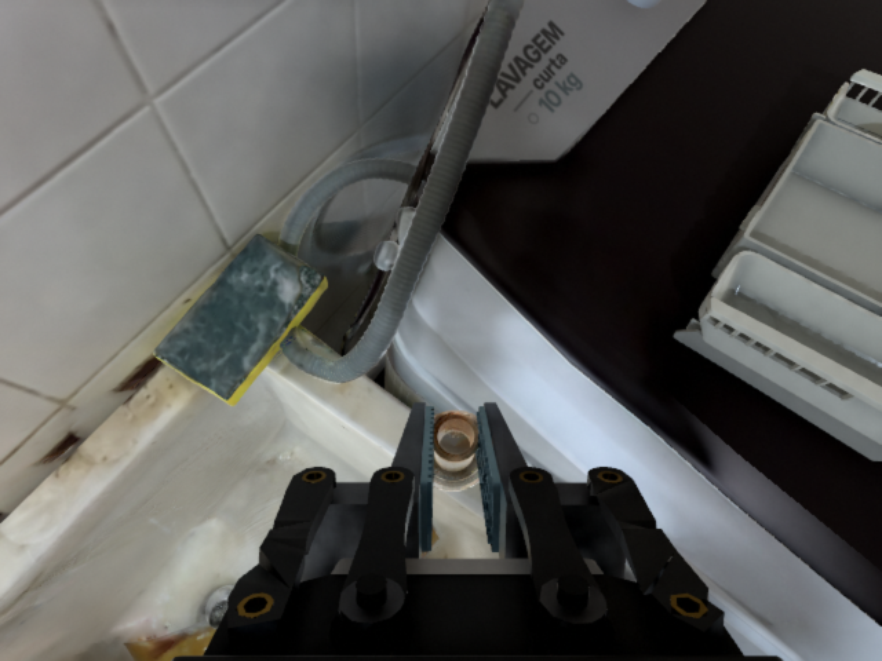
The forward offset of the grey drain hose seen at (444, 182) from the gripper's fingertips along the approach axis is 11.0 centimetres.
